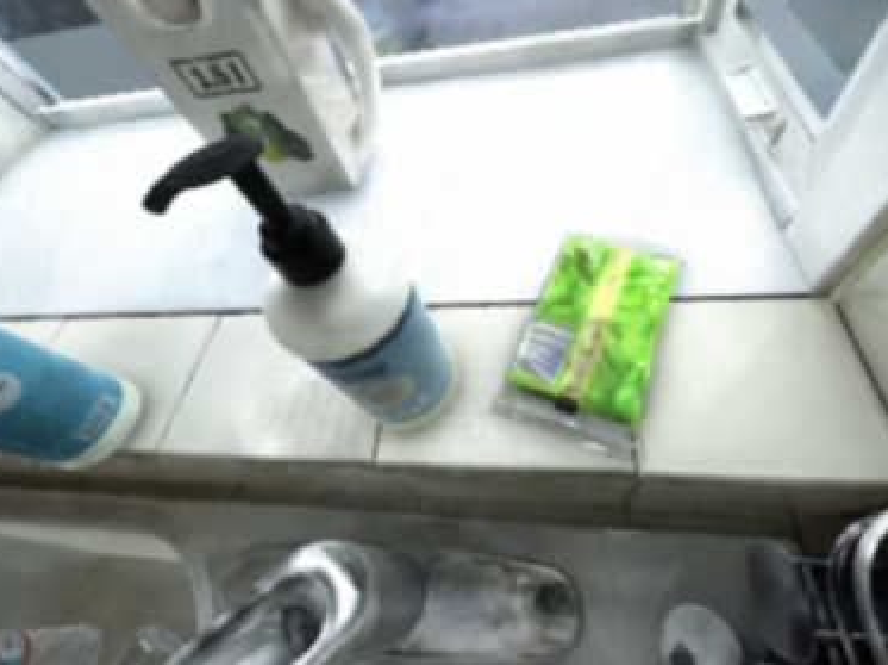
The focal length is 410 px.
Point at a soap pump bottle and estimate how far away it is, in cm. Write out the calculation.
Location: (365, 299)
Edge pixels: (316, 369), (421, 300)
Apparent size = √((421 − 316)² + (369 − 300)²) = 126 px
Physical size ≈ 5.5 cm
Distance from the camera = focal length × physical size / apparent size = 410 × 5.5 / 126 = 17.9 cm
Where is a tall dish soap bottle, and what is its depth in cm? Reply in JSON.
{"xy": [41, 420], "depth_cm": 23.8}
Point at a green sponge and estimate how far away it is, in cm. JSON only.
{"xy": [591, 284], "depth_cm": 27.2}
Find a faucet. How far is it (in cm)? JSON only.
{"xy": [496, 608], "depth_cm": 25.9}
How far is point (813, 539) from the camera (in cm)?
26.3
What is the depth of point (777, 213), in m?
0.294
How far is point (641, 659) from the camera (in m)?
0.245
